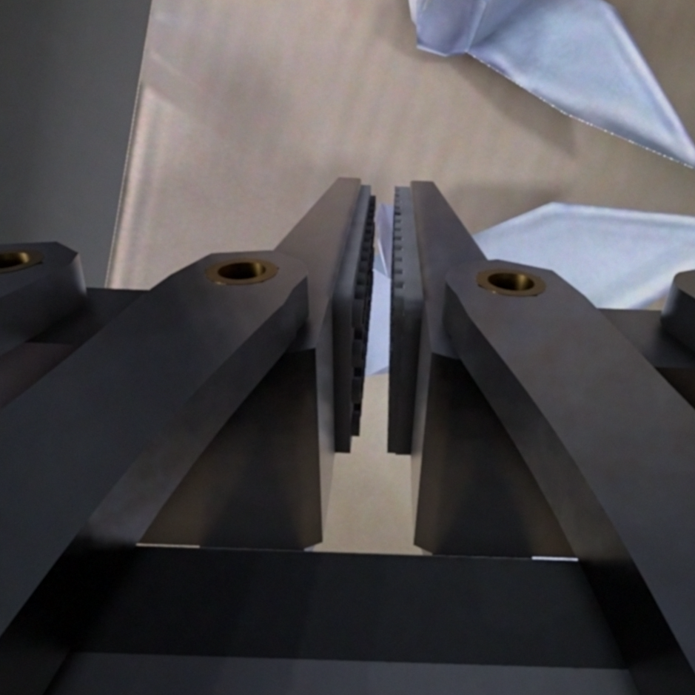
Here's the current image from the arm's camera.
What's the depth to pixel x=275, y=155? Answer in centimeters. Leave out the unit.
20
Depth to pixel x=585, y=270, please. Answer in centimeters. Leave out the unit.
13
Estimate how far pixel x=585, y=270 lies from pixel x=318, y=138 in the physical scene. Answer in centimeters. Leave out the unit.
12
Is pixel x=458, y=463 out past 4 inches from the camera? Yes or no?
no
